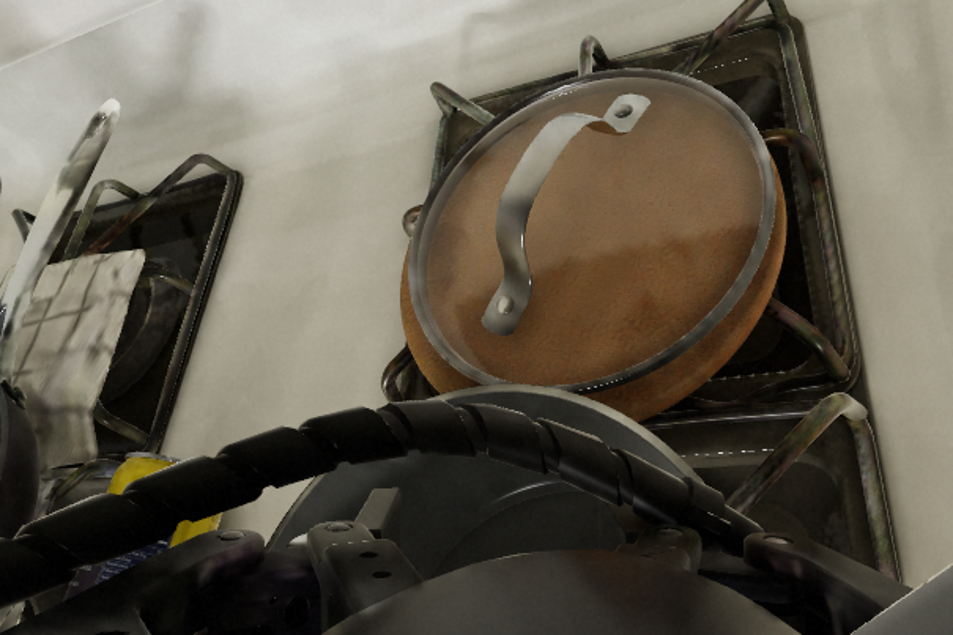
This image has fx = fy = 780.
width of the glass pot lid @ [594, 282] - 165 mm
